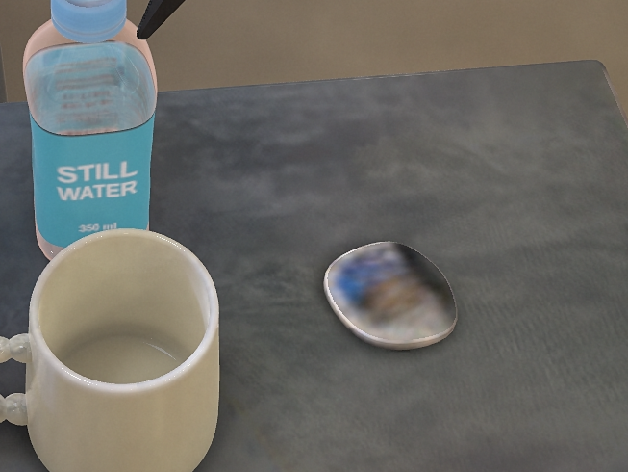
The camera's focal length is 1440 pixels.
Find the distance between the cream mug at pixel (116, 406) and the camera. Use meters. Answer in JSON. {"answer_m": 0.579}
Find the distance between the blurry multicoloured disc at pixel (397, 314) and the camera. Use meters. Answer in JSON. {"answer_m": 0.710}
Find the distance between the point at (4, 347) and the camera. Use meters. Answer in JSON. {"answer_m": 0.593}
